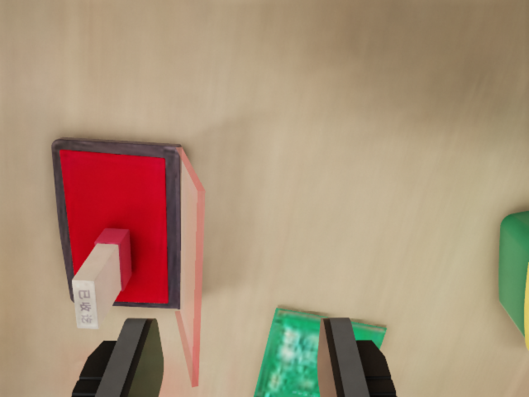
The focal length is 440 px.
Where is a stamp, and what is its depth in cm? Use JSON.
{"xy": [89, 288], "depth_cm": 25.3}
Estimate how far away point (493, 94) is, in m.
0.284
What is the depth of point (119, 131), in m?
0.293
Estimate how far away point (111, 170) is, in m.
0.294
